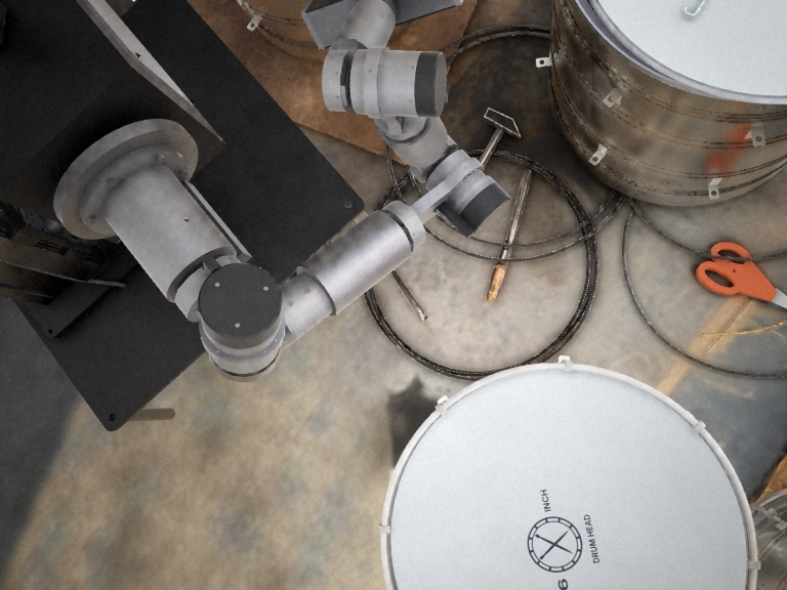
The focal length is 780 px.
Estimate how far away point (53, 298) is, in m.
1.150
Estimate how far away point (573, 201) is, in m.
1.378
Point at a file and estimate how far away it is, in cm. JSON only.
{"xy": [515, 218], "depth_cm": 139.2}
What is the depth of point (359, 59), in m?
0.643
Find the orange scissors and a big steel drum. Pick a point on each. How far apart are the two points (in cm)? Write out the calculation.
Orange scissors: pixel (749, 283), depth ≈ 130.8 cm
Big steel drum: pixel (684, 125), depth ≈ 100.0 cm
Difference in the image plane ≈ 30.0 cm
Depth difference = 130.8 − 100.0 = 30.8 cm
Straight-line distance = √(difference in the image plane² + depth difference²) = √(30.0² + 30.8²) = 43.0 cm
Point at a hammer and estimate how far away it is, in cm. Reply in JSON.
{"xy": [507, 124], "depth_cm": 140.8}
